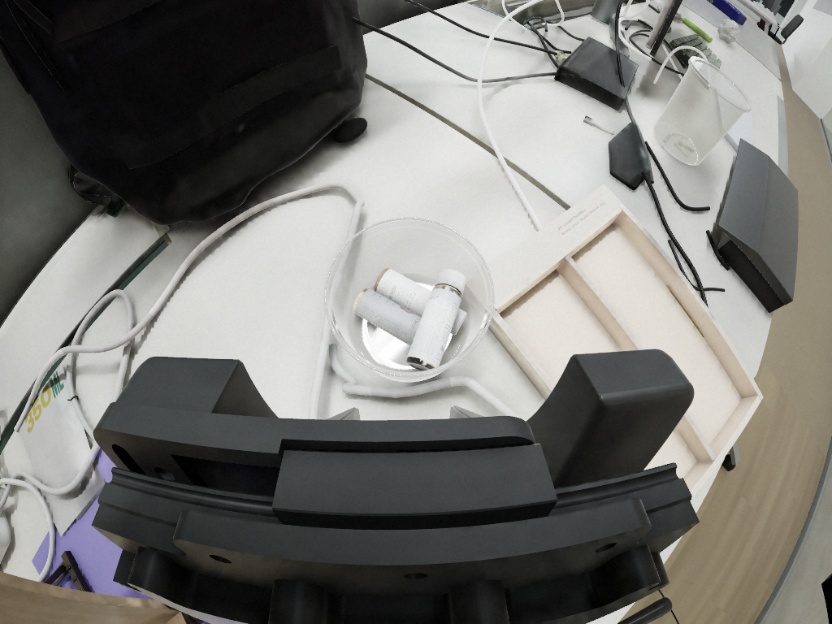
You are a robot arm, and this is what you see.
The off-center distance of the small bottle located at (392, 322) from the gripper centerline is 0.3 in left.
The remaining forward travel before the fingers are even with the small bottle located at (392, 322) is 4.9 in.
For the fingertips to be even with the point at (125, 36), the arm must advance 6.3 in.
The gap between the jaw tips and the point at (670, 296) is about 12.1 in.
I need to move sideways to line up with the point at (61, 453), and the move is 14.8 in left.
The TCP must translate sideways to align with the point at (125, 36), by 8.6 in left.
